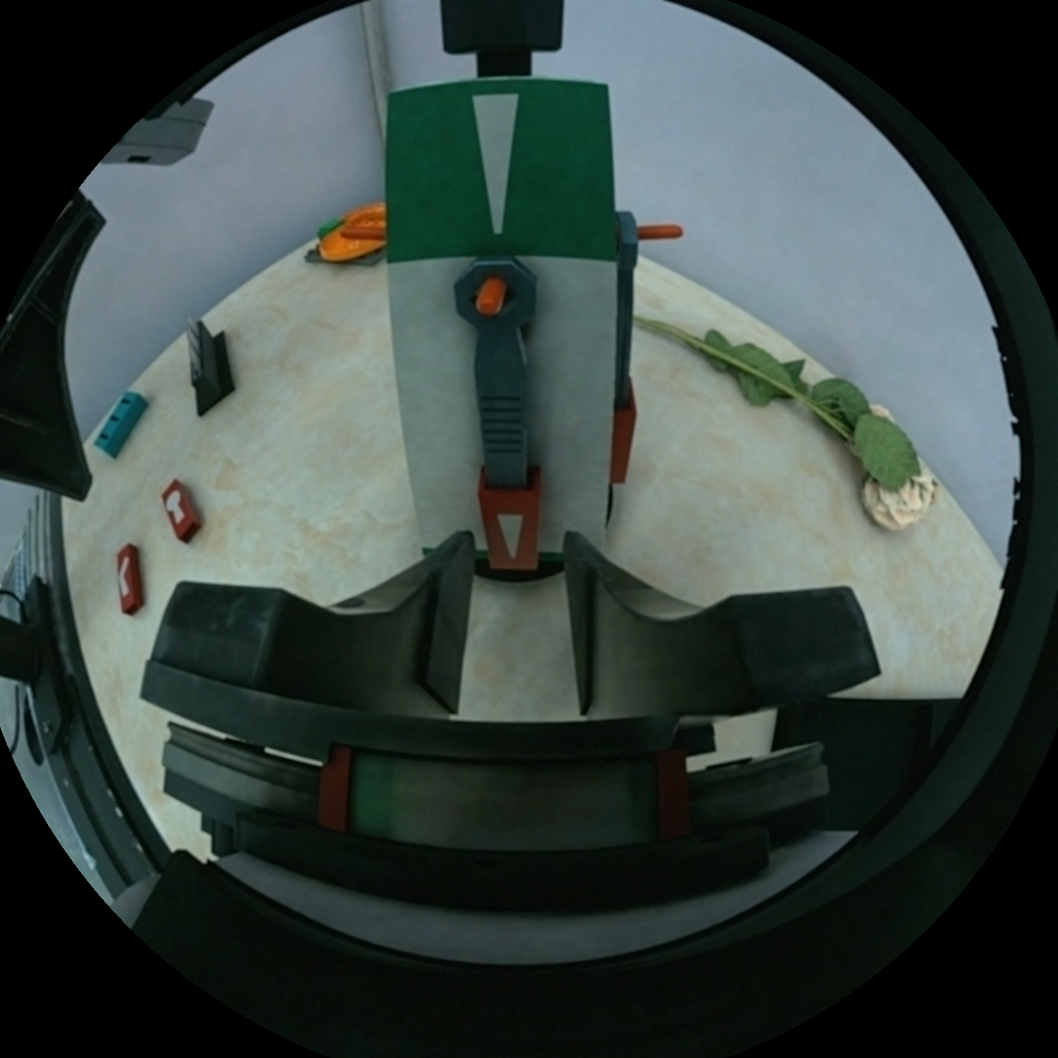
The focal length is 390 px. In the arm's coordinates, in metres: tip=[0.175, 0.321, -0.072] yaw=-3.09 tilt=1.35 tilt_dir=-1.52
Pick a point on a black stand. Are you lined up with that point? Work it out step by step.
Black stand: pixel (207, 391)
Spot straight below the gripper: (516, 543)
Error right in the picture ~ -0.283 m
Error up in the picture ~ 0.157 m
Picture right, in the arm's axes = (cos(yaw), sin(yaw)) = (cos(-3.09), sin(-3.09)) = (-0.999, -0.052)
Picture up, in the arm's axes = (-sin(yaw), cos(yaw)) = (0.052, -0.999)
Move = error right * picture right + error up * picture up = -0.283 * (-0.999, -0.052) + 0.157 * (0.052, -0.999) = (0.291, -0.142) m
Goal = tip + move = (0.175, 0.321) + (0.291, -0.142) = (0.466, 0.179) m
Length of the move = sqrt(0.291**2 + (-0.142)**2) = 0.324 m
Lined up (within 0.02 m)? 0.324 >= 0.02, so no
